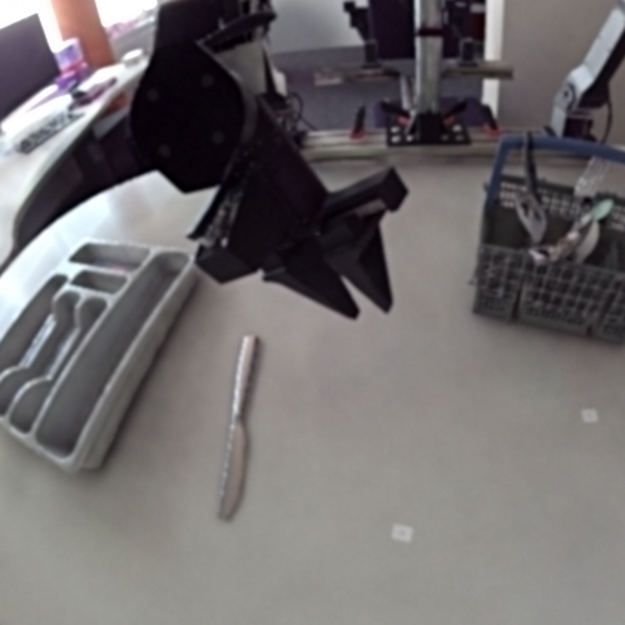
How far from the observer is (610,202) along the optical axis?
1.254 ft

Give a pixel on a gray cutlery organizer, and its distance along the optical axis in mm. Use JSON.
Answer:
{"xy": [128, 302], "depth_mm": 542}

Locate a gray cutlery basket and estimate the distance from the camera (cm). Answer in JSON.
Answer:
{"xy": [501, 239], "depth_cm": 44.5}

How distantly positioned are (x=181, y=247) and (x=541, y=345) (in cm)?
56.4

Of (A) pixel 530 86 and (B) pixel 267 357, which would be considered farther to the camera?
(A) pixel 530 86

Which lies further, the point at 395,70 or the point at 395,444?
the point at 395,70

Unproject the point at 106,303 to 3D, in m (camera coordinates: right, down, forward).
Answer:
(-0.302, -0.003, 0.536)

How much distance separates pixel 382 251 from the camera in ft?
0.93

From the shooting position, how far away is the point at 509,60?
4.202 ft

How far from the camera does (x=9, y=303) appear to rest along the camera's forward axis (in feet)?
2.13

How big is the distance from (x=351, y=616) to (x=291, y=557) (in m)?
0.08

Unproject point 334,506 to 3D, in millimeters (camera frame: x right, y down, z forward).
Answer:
(17, 192, 365)

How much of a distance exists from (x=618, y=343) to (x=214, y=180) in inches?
18.92

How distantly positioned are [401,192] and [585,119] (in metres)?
0.62

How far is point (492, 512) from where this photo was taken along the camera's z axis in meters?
0.33

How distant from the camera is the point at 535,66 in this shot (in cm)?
126.9

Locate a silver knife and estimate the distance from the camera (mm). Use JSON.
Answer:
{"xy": [233, 477], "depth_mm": 397}

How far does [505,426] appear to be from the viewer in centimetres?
37.6

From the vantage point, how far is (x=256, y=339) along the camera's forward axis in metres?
0.50

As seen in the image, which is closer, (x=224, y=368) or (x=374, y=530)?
(x=374, y=530)
